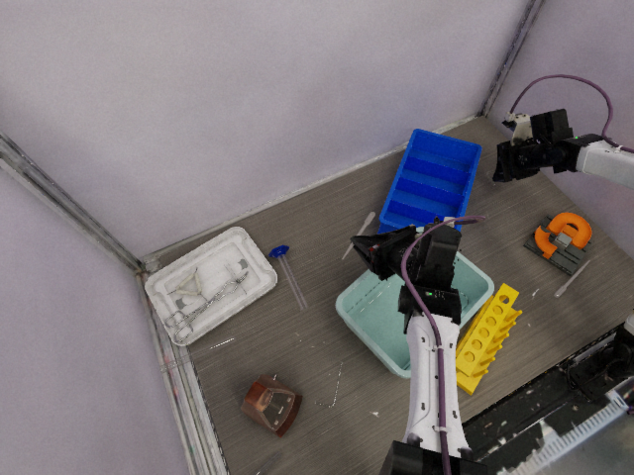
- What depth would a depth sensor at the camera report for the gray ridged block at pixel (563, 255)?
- Approximately 94 cm.
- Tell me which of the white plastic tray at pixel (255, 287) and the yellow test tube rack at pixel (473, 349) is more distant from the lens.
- It would be the white plastic tray.
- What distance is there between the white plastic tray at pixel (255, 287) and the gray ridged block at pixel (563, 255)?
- About 80 cm, straight-line.
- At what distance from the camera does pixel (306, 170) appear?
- About 107 cm from the camera.
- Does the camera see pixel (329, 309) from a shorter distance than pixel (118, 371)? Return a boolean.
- False
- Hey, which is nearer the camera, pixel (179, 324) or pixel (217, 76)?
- Pixel (217, 76) is in front.
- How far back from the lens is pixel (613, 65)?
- Its depth is about 84 cm.
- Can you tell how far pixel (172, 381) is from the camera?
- That's 90 cm.
